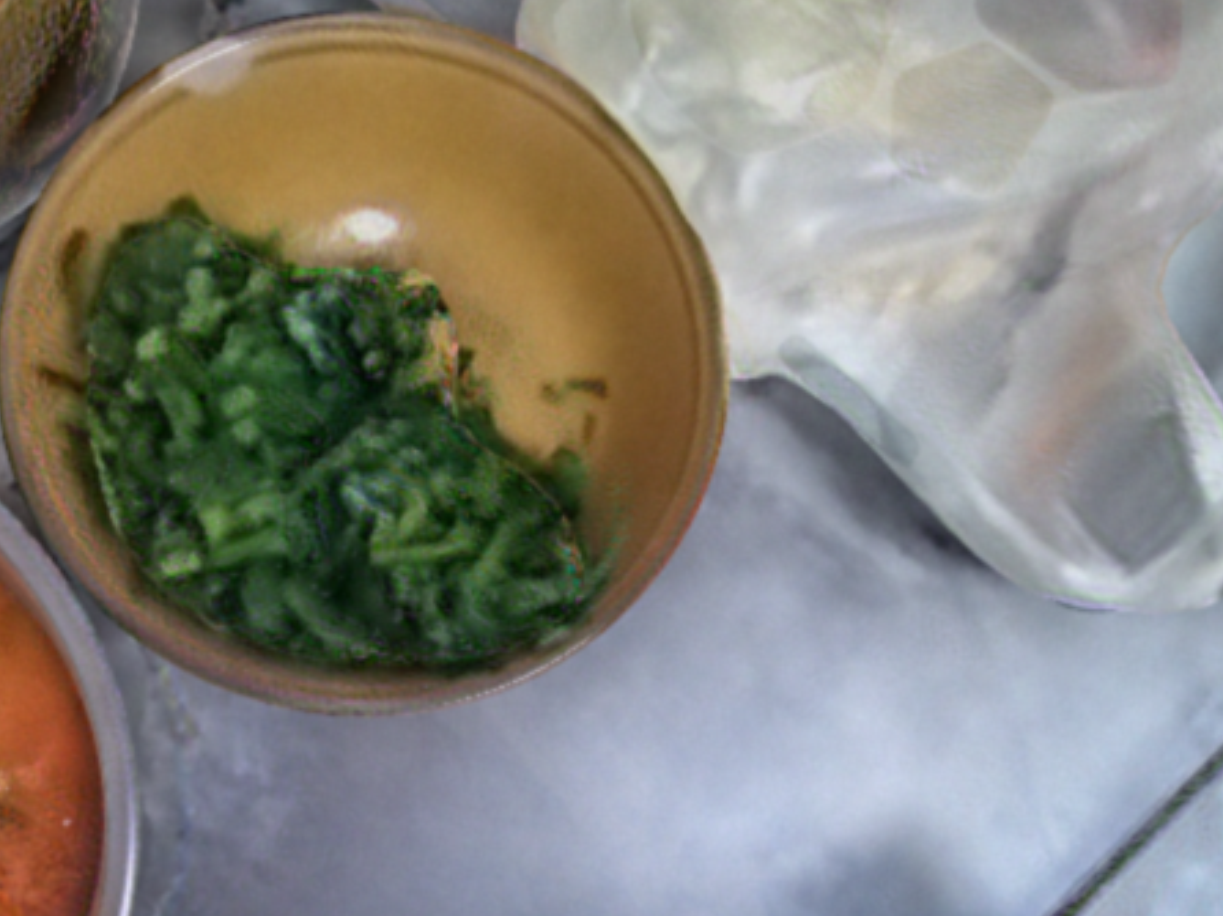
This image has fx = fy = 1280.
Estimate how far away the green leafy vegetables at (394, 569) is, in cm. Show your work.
Physical size ≈ 2.3 cm
Endpoints: (380, 529), (410, 611)
Size in pixels = sqrt((410 - 380)^2 + (611 - 529)^2) = 87 px
Depth = focal length * physical size / size in pixels = 1280 * 2.3 / 87 = 33.8 cm
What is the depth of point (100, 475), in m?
0.345
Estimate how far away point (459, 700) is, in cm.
33.2
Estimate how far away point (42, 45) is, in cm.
30.1
